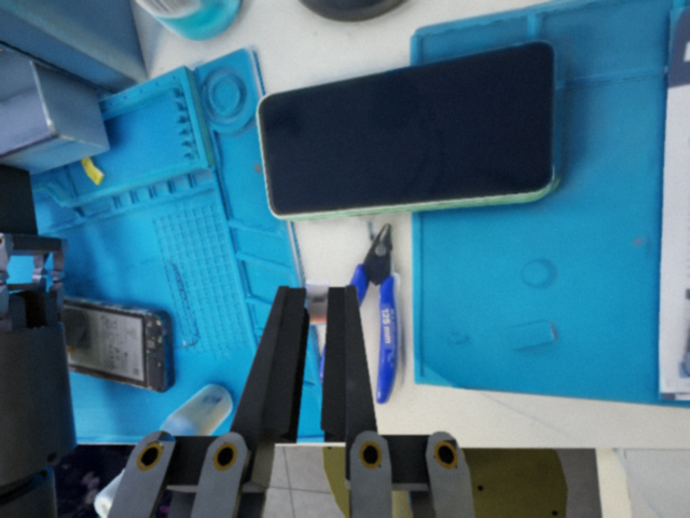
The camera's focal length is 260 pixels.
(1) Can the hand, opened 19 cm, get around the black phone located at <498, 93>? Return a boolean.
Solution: true
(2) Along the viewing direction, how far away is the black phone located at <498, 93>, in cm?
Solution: ~13.6 cm
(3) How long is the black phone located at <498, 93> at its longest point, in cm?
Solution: ~16.3 cm
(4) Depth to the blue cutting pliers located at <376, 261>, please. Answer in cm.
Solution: ~17.7 cm
